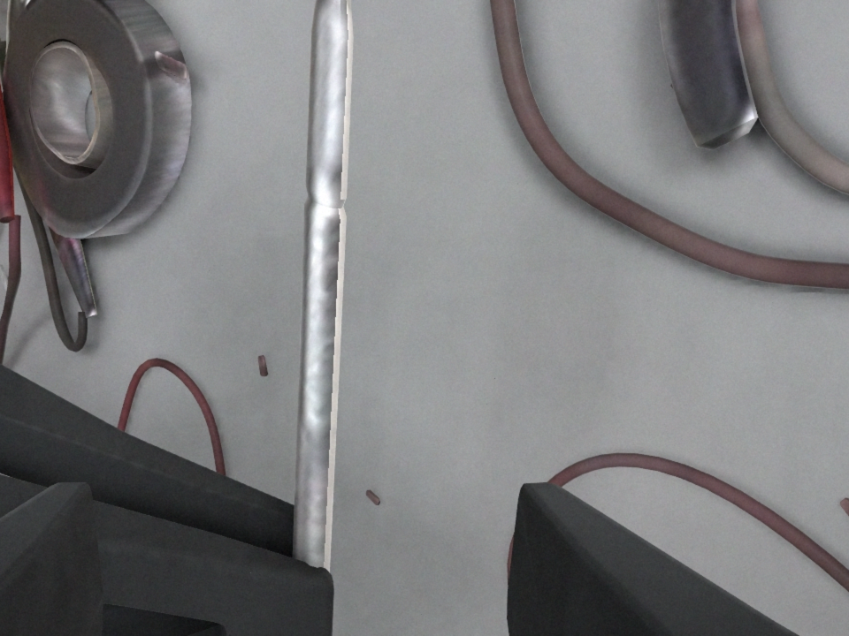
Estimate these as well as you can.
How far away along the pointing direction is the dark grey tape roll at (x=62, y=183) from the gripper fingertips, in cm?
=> 24.9 cm
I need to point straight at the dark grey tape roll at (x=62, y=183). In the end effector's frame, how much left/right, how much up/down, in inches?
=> left: 3.1 in / down: 2.2 in
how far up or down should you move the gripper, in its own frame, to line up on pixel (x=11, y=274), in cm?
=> down: 8.5 cm
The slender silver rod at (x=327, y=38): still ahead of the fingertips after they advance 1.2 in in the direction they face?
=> yes
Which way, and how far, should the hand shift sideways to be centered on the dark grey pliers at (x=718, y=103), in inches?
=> right: 3.0 in
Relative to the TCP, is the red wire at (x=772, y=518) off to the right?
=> yes
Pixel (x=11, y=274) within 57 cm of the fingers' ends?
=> yes
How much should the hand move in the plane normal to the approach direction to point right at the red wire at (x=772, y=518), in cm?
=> right: 9.4 cm / down: 7.3 cm
